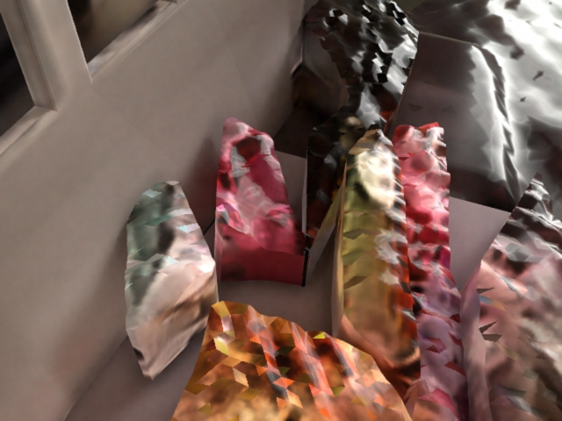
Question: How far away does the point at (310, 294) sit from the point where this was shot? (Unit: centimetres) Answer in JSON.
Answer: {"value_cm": 26.4}

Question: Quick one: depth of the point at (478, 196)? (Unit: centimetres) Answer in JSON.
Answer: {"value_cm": 32.1}

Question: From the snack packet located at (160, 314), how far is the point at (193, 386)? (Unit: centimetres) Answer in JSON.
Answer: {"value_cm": 3.9}

